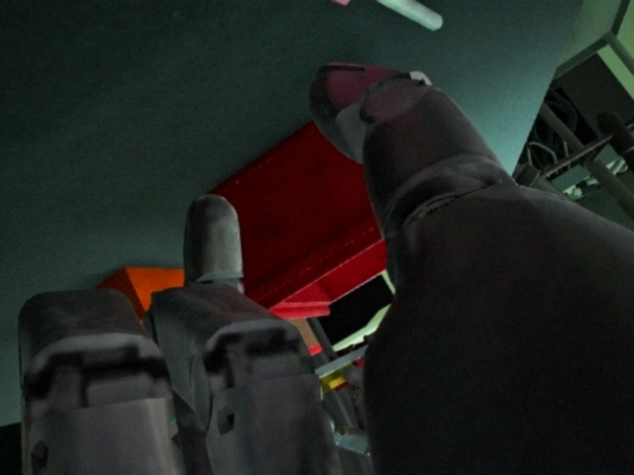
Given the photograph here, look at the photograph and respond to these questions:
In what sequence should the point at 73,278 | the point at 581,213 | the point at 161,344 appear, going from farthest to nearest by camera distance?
the point at 73,278, the point at 161,344, the point at 581,213

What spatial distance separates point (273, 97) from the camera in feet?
0.869

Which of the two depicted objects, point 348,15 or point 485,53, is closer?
point 348,15

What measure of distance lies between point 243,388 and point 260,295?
0.232 metres

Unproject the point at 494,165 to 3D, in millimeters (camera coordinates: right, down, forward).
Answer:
(27, -11, 87)

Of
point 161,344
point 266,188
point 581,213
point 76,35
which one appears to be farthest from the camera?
point 266,188

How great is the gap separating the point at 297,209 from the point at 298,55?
0.085 metres

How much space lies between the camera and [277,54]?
23.6 cm

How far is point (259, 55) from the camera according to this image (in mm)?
230

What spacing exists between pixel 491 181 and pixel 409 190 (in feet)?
0.041

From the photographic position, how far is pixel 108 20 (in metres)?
0.174

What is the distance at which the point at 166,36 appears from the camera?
0.193 metres

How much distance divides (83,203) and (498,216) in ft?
0.759

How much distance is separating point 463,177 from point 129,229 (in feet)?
0.841

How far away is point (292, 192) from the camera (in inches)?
11.99

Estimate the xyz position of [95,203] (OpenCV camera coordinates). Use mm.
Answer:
(-103, -16, 269)

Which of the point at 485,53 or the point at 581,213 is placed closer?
the point at 581,213

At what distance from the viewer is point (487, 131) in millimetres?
504

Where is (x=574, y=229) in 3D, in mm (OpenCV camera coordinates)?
(29, -1, 64)

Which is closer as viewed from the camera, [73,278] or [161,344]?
[161,344]

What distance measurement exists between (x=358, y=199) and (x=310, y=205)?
0.025m

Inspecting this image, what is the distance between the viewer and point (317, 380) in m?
0.075

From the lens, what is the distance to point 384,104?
0.109m
